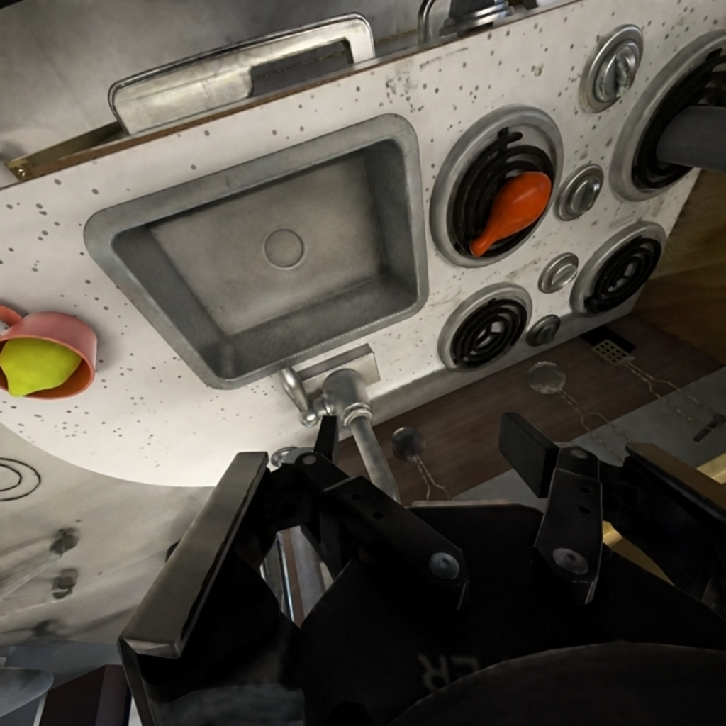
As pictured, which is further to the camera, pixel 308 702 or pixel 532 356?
pixel 532 356

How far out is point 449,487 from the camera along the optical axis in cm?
39.1

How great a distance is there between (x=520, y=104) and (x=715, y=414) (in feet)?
1.145

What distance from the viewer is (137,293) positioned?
244mm

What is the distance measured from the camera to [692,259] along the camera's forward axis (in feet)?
1.344

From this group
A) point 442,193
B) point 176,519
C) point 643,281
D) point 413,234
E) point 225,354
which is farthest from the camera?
point 176,519

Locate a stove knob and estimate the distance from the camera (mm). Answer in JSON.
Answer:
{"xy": [580, 195], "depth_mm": 317}

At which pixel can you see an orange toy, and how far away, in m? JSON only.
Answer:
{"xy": [531, 191], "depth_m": 0.258}

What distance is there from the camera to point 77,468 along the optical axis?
1.041 meters

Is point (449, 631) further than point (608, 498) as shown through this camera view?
No

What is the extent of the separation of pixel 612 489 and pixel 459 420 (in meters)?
0.351

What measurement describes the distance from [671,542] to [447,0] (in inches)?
17.33

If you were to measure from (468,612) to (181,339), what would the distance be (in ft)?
0.961

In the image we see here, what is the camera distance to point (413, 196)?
26.9 cm

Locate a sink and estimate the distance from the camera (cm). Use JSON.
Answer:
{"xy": [331, 249], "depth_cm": 34.5}

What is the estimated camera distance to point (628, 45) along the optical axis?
24.0 centimetres

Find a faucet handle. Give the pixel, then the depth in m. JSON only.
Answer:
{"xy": [283, 372], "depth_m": 0.311}

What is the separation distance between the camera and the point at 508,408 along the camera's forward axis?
44.7 centimetres

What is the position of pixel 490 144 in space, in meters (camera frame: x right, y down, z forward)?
(0.102, -0.176, 0.254)

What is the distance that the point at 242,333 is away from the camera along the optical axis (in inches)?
14.41

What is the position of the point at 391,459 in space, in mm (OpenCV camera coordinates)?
(38, 132, 431)
